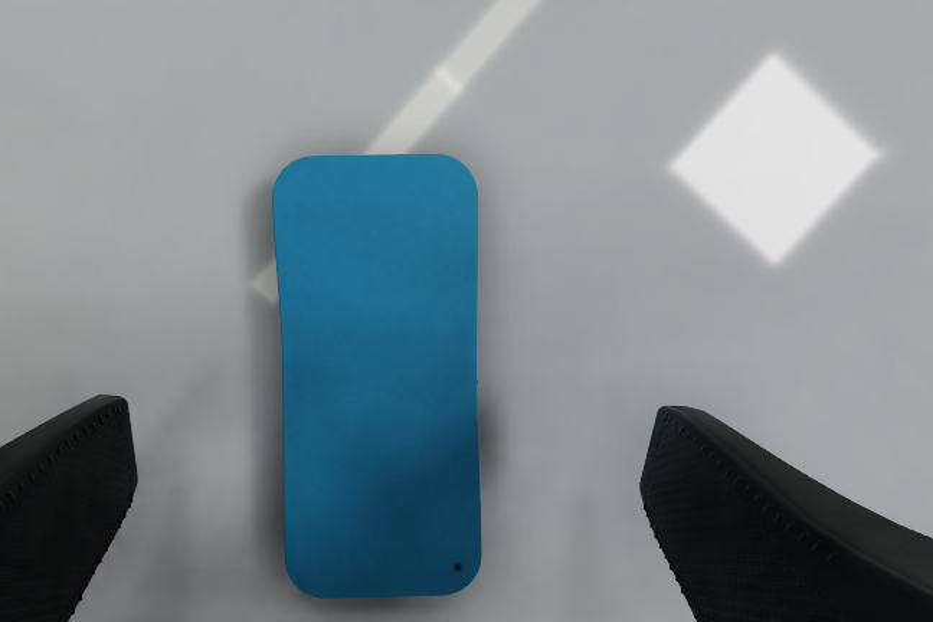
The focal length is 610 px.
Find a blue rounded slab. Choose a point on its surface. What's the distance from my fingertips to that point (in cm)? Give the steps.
Where the fingertips would meet: at (391, 435), depth ~ 12.1 cm
Blue rounded slab: at (403, 239), depth ~ 14.4 cm
Ahead = object depth - fingertip depth = 14.4 - 12.1 = 2.3 cm
Right of the fingertips ~ 0.3 cm
Down from the fingertips ~ -4.2 cm
Straight-line distance = sqrt(ahead**2 + right**2 + down**2) = sqrt(2.3**2 + 0.3**2 + (-4.2)**2) = 4.8 cm
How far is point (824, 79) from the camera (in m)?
0.159
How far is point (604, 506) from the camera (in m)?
0.167
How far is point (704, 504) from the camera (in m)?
0.100
